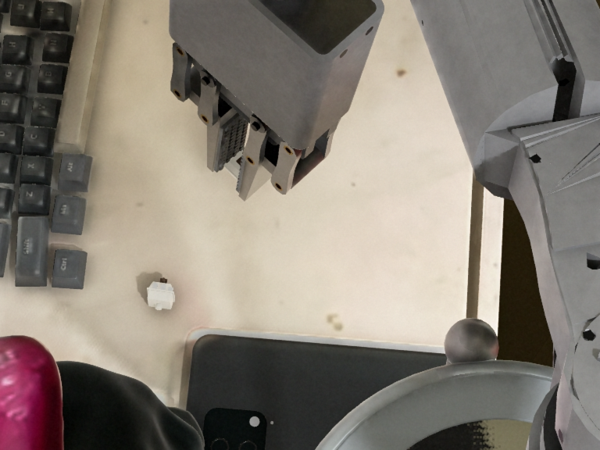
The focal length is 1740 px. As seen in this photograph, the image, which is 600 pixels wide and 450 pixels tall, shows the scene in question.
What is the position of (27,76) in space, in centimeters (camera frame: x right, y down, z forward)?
(-16.1, -8.8, 103.2)

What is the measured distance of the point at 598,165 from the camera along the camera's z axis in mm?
525

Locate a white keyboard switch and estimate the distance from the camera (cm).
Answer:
[165, 295], 97.0 cm

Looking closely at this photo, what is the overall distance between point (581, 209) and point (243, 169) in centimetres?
43.0

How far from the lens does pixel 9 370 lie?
76.1 cm

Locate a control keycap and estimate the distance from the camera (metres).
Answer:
[69, 272], 0.980 metres

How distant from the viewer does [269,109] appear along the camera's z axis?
2.714 ft

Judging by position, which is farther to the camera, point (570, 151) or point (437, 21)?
point (437, 21)

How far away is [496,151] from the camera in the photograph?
0.540 meters

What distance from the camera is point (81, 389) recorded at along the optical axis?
820 mm

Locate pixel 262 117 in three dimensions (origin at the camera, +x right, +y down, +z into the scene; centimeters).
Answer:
(-1.8, -5.2, 84.1)

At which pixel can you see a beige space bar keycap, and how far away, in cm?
(79, 78), 102.7 cm

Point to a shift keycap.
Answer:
(33, 229)

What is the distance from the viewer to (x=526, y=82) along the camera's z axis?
0.529 metres

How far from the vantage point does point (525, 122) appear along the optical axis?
536mm

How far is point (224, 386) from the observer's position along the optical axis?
95.4cm

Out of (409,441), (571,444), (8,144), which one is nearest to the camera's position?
(571,444)

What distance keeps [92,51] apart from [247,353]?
0.210 m

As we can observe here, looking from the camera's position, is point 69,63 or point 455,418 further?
point 69,63

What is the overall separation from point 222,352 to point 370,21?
0.264 meters

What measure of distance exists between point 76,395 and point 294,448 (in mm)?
167
